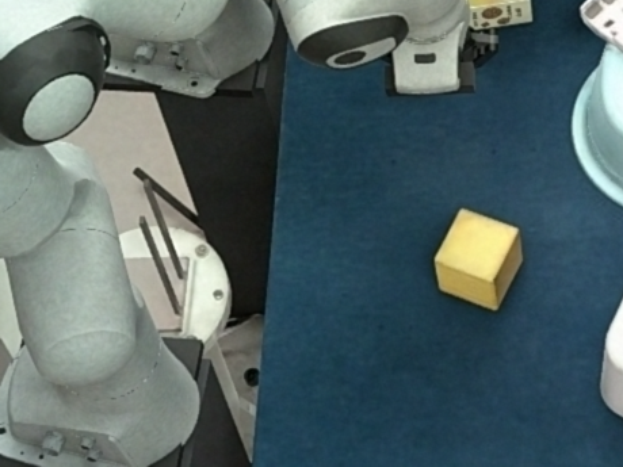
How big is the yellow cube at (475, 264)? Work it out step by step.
Physical size: about 9.7 cm
Endpoints: (463, 298), (493, 219)
Size in pixels = sqrt((493 - 463)^2 + (298 - 219)^2) = 85 px
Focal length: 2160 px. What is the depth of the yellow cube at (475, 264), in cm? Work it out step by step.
Distance = focal length * physical size / size in pixels = 2160 * 9.7 / 85 = 246.5 cm
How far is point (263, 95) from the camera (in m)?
2.601
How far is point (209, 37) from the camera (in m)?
2.521
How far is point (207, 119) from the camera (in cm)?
266.3
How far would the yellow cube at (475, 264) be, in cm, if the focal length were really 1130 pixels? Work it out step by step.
Distance = focal length * physical size / size in pixels = 1130 * 9.7 / 85 = 129.0 cm
